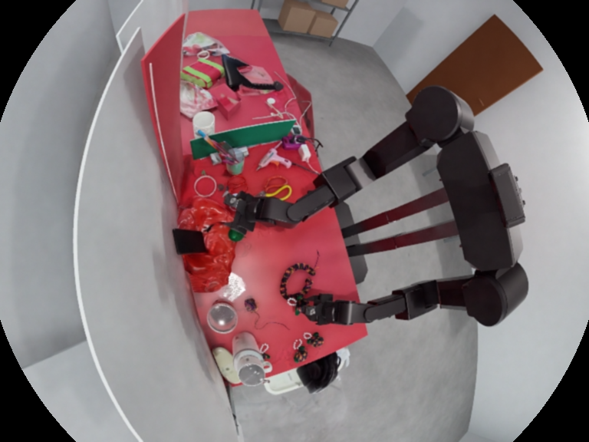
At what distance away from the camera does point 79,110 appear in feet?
3.352

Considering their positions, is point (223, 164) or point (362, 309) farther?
point (223, 164)

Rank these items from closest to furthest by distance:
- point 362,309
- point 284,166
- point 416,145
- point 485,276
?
1. point 485,276
2. point 416,145
3. point 362,309
4. point 284,166

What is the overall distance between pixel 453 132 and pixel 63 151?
2.181 metres

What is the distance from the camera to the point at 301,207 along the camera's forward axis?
56.7cm

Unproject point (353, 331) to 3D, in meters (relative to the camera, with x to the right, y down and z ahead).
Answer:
(0.249, 0.464, 0.791)

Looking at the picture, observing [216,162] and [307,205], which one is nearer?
[307,205]

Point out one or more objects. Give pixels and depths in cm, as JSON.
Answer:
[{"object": "pink box", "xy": [220, 96], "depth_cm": 78.8}, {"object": "green divider board", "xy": [264, 130], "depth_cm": 75.5}, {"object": "pink glue gun", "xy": [268, 157], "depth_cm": 82.4}, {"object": "red plastic bag", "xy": [222, 252], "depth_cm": 68.4}, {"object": "multicoloured yarn ring", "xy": [291, 268], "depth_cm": 75.6}]

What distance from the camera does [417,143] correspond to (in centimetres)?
40.4

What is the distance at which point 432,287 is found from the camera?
59.2 centimetres

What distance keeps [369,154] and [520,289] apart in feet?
1.698

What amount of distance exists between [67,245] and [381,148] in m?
1.924

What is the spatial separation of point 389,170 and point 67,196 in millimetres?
2026

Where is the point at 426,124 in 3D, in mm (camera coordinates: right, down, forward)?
(271, -199, 353)

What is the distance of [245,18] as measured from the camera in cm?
108.6

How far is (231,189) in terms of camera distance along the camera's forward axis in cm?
76.9

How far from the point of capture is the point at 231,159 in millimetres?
615

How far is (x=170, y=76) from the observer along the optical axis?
285 mm
